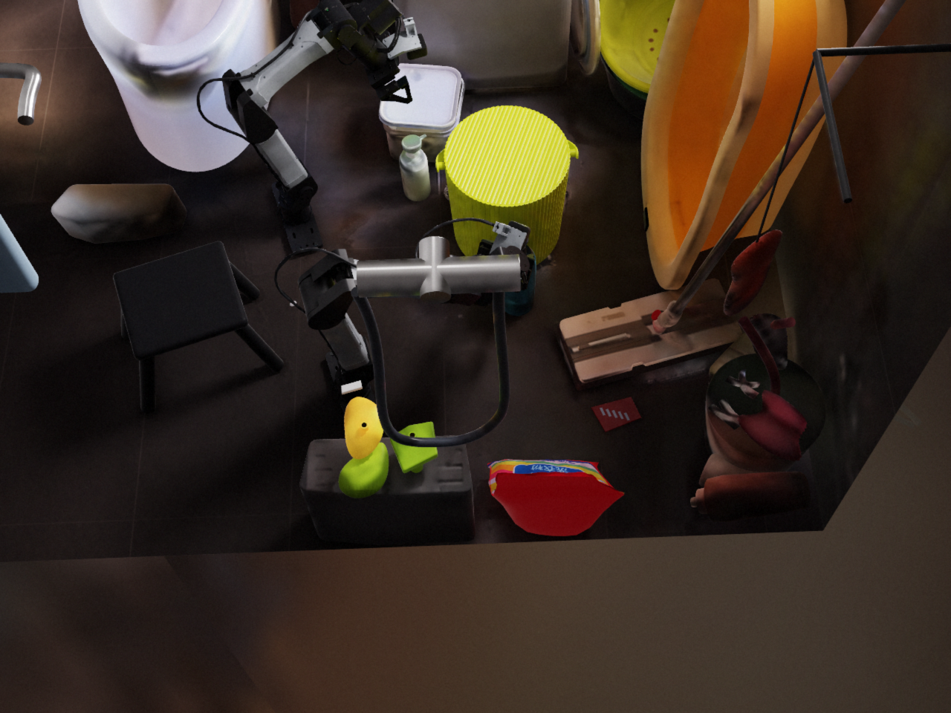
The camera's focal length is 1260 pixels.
Prompt: Determine whether the laundry detergent bag is narrower than 0.4 metres.
Response: Yes.

Prompt: the depth at the flat mop @ (647, 322)? Use meters.
Response: 2.60 metres.

Prompt: What depth does the camera see the brown block @ (131, 220) at? Use meters.
Response: 2.69 metres.

Prompt: Could you tell me whether the brown block @ (131, 220) would fit into a gap 0.06 metres wide?
Response: No.

Prompt: Give me the longest visible dimension of the brown block @ (131, 220). Use meters.
Response: 0.28 metres.

Prompt: Measure the laundry detergent bag for me, longest side. Use meters.
Response: 0.22 metres.

